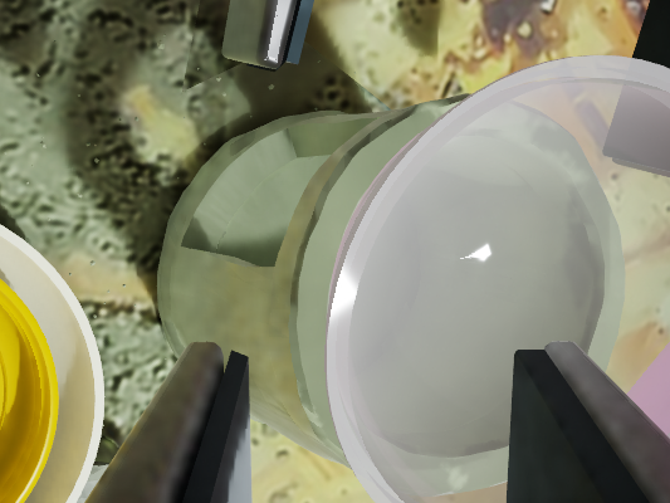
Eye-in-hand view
What distance is the surface at [333, 488] from the camera at? Measure in inches.
8.8 inches.
how far away is the surface at [361, 172] from the camera in this shot
Measure in inches.
5.3 inches.
Is it more than 11 inches from the camera to the surface at [91, 347]? Yes or no?
No.
What is the distance between the camera and the surface at [425, 116]? Measure in inches.
5.5 inches.
